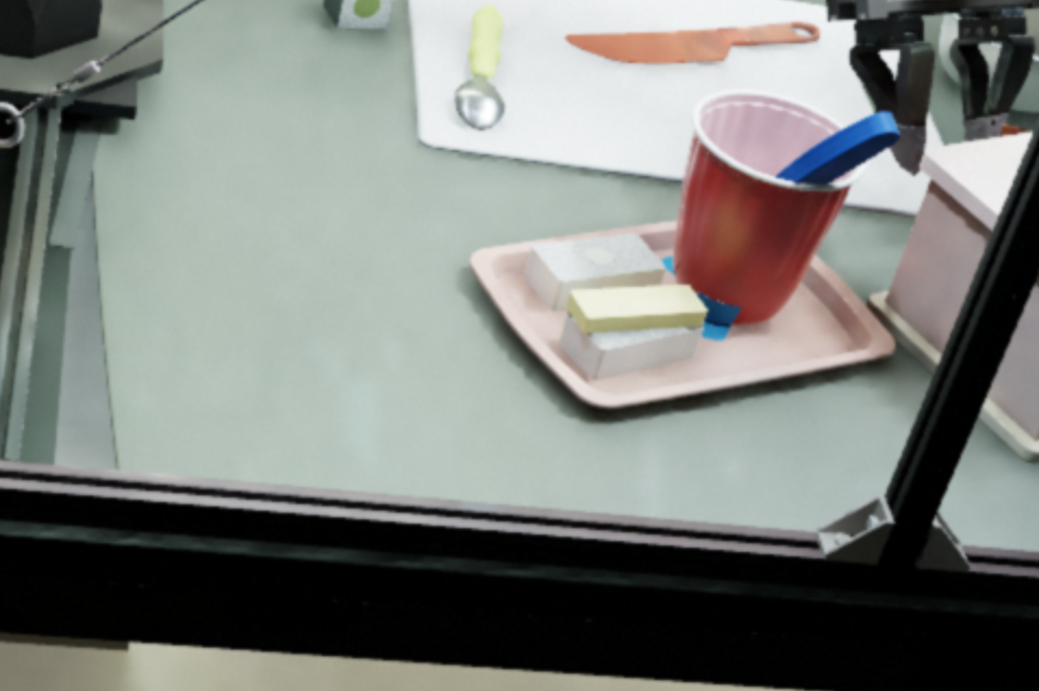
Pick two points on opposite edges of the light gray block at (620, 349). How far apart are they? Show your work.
Real size ≈ 7.7 cm
Opposite edges: (558, 343), (693, 358)
Size in the image = √((693 - 558)² + (358 - 343)²) = 136 px
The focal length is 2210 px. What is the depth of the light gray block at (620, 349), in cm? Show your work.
Distance from the camera = focal length · real size / size in the image = 2210 · 7.7 / 136 = 125.1 cm
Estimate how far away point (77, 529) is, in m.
1.012
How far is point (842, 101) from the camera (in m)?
1.511
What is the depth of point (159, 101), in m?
1.332
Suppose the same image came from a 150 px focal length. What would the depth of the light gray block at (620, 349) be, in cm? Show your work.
Distance from the camera = focal length · real size / size in the image = 150 · 7.7 / 136 = 8.5 cm
